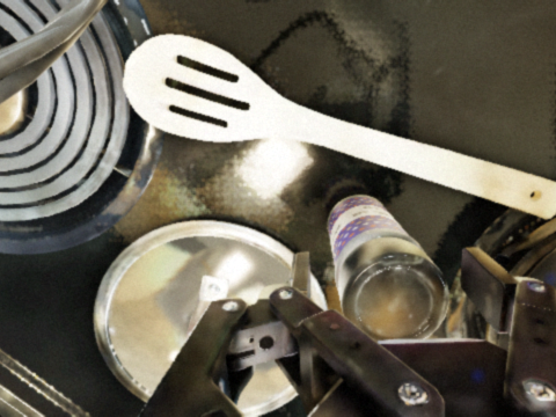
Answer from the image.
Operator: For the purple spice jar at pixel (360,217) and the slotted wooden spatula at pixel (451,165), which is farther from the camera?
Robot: The slotted wooden spatula.
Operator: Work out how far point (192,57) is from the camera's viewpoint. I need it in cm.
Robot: 21.0 centimetres.
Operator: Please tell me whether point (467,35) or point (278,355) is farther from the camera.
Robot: Point (467,35).
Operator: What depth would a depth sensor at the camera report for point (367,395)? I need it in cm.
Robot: 6.8 centimetres.
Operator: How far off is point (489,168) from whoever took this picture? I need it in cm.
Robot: 20.6 centimetres.
